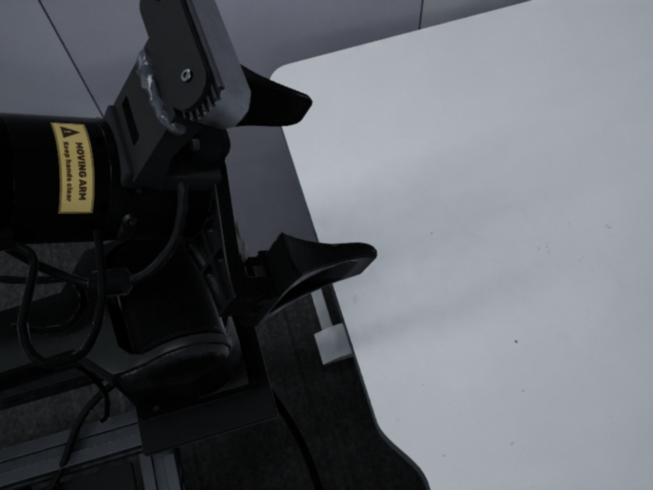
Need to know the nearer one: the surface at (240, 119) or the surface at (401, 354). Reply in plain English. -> The surface at (240, 119) is in front.
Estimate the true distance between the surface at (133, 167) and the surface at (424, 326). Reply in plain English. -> They're about 396mm apart.
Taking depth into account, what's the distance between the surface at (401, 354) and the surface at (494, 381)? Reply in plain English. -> About 83mm.
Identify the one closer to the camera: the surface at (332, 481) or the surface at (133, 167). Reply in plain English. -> The surface at (133, 167) is closer.
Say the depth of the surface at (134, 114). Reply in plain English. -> Roughly 310mm.
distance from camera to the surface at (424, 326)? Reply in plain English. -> Around 651mm.
